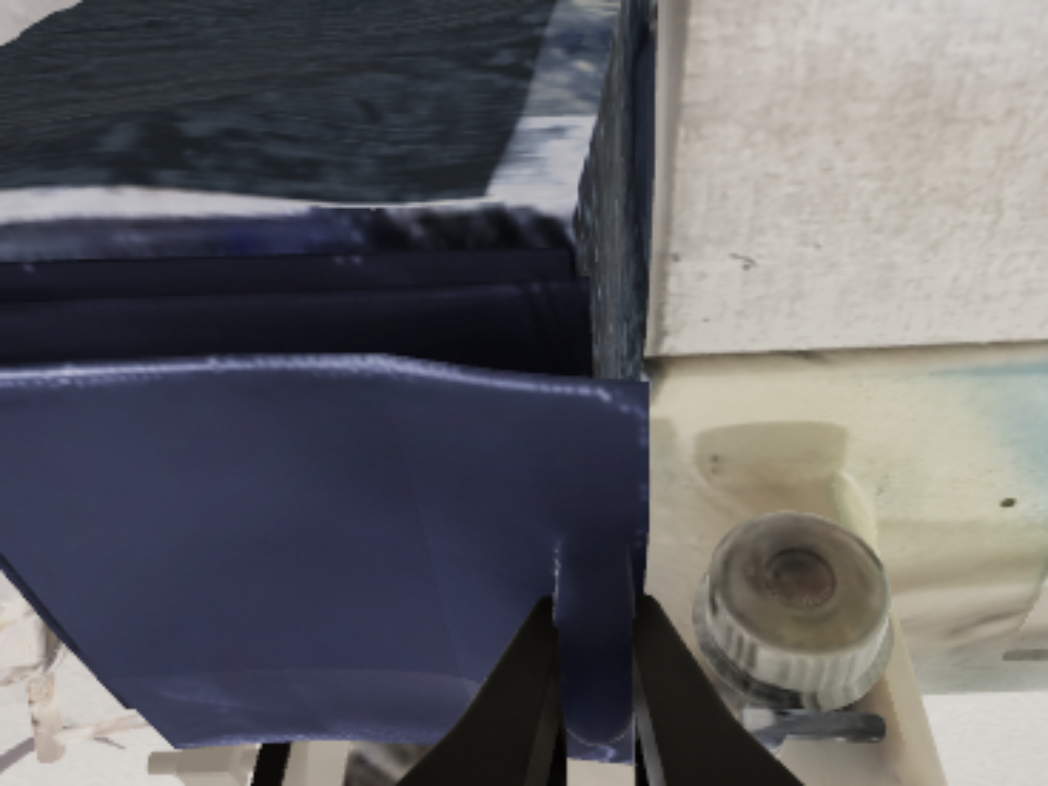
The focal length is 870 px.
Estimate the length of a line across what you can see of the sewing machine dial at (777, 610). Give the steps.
Real size: about 4.4 cm
Edges: (692, 610), (890, 610)
Apparent size = 890 - 692 = 198 px
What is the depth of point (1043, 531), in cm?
26.2
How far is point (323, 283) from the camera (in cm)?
9.1
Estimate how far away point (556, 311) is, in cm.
9.3
